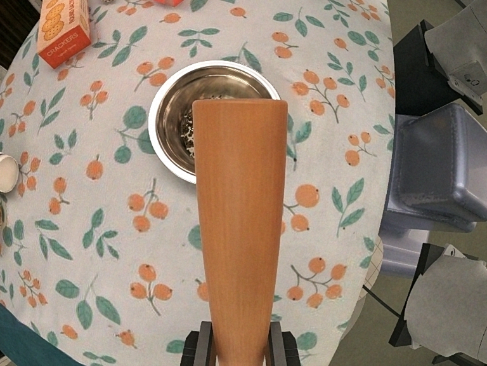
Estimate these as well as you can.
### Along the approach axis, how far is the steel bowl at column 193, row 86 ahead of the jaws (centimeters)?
18.7 centimeters

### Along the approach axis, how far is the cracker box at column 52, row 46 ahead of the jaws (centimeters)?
19.6 centimeters

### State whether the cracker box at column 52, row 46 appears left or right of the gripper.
left

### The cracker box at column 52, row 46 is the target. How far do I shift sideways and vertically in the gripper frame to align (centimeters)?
left by 27.2 centimeters and up by 22.0 centimeters

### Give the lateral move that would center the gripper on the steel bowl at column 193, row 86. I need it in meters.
left by 0.053 meters

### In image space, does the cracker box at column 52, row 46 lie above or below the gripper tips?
above

